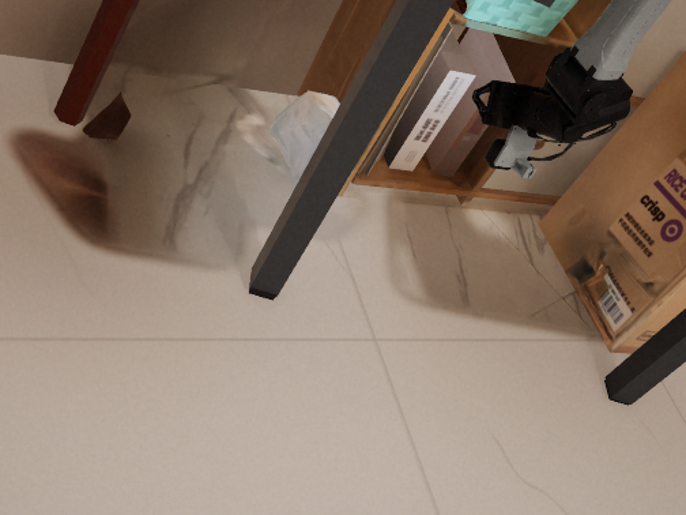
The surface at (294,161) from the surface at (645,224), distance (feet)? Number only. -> 1.9
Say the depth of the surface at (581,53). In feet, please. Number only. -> 3.7
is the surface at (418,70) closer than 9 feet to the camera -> yep
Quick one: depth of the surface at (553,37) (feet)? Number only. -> 4.1
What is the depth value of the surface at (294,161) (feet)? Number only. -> 4.6
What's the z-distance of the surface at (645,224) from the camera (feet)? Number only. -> 4.6
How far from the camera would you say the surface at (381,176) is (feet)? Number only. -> 4.6
